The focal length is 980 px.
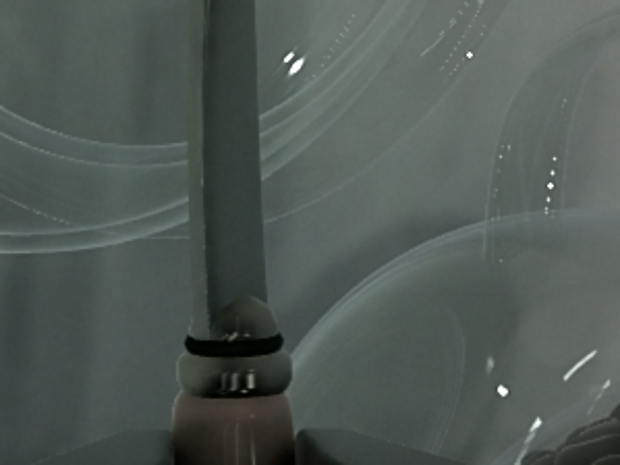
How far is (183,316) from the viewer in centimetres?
11.4

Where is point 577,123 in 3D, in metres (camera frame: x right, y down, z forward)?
(0.044, -0.018, 0.167)

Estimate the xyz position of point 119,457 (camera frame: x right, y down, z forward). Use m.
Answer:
(-0.012, 0.014, 0.060)

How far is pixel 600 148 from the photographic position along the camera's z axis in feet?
0.580

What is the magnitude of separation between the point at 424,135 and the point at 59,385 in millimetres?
61

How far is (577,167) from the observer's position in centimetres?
17.3

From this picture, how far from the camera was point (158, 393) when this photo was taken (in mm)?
116

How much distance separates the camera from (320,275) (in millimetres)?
131

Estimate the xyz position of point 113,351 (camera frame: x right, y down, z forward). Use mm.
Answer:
(-22, 13, 107)

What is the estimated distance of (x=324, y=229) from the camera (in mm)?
128

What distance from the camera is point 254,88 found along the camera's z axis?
7.1cm

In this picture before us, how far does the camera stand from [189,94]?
0.068m

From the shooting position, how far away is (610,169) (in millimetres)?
183
